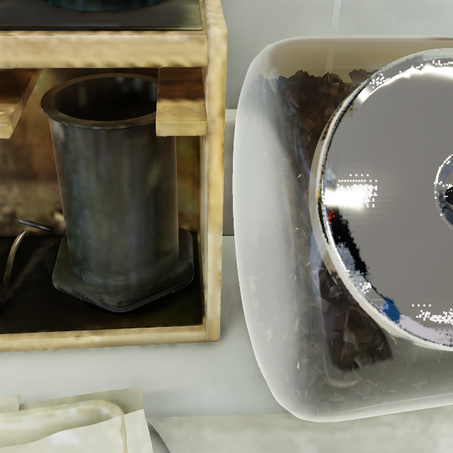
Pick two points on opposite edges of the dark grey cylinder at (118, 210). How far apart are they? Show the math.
Actual size: about 14.6 cm
Endpoints: (109, 73), (126, 314)
Size in the image = sqrt((126 - 109)^2 + (314 - 73)^2) = 242 px
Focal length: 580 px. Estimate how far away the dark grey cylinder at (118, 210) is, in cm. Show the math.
Depth = focal length * actual size / size in the image = 580 * 14.6 / 242 = 35.0 cm
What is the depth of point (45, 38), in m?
0.254
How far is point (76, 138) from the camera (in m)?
0.306
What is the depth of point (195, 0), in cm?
29.8
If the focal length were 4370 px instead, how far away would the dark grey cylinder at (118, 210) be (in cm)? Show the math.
Depth = focal length * actual size / size in the image = 4370 * 14.6 / 242 = 263.6 cm
